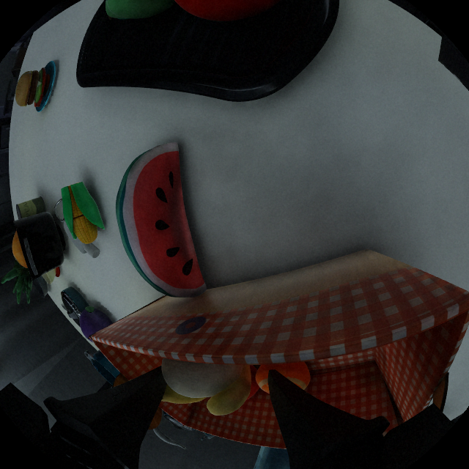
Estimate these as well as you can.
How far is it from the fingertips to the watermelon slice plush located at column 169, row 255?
0.093 m
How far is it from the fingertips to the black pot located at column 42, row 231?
0.342 m
